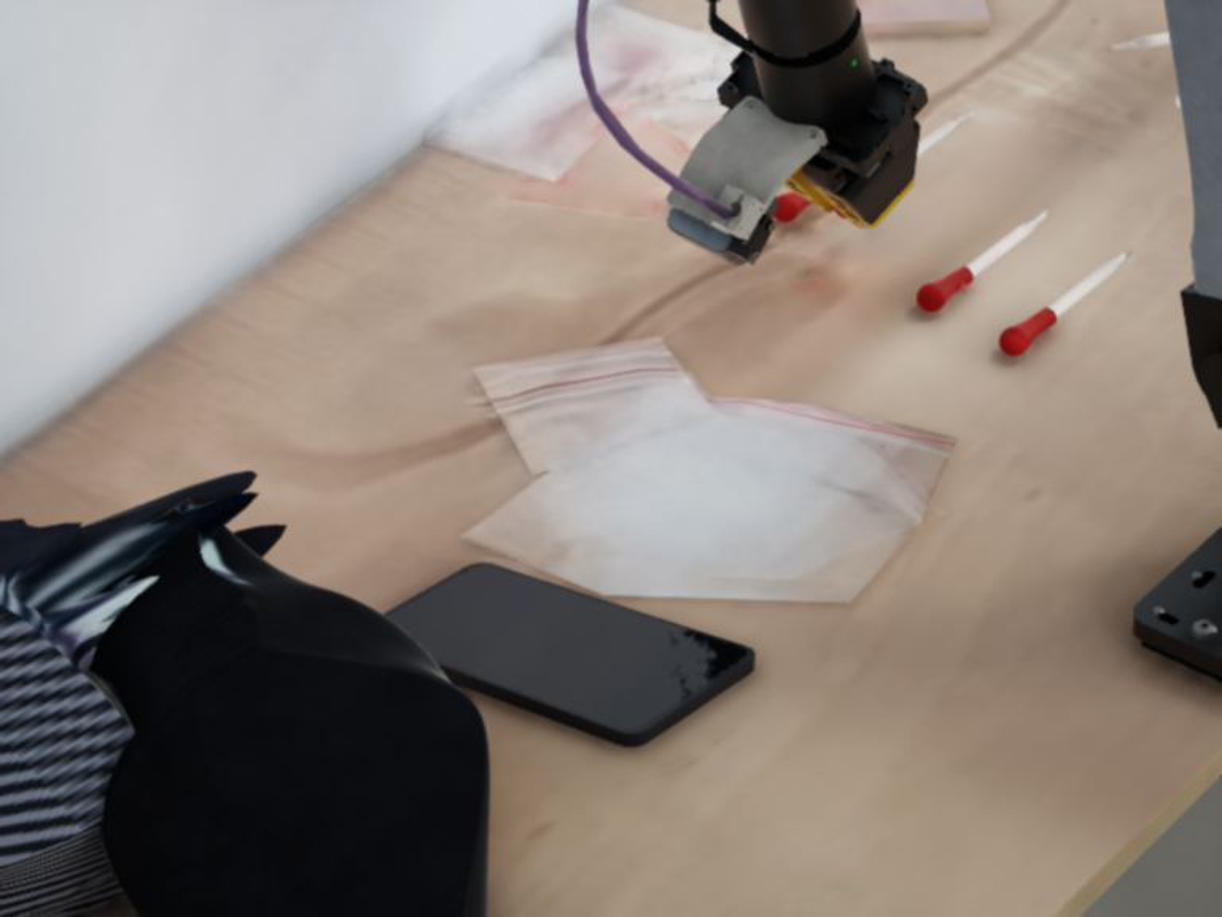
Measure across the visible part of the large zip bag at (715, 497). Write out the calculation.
Actual span: about 19.8 cm
Endpoints: (520, 491), (929, 504)
Span in the image = sqrt((929 - 520)^2 + (504 - 491)^2) = 409 px
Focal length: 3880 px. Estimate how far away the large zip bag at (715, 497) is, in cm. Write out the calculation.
Distance from the camera = focal length * actual span / span in the image = 3880 * 19.8 / 409 = 187.8 cm
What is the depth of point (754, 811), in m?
1.704
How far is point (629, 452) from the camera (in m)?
1.909
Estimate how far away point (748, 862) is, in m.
1.678
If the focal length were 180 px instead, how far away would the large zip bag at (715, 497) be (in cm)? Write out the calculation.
Distance from the camera = focal length * actual span / span in the image = 180 * 19.8 / 409 = 8.7 cm
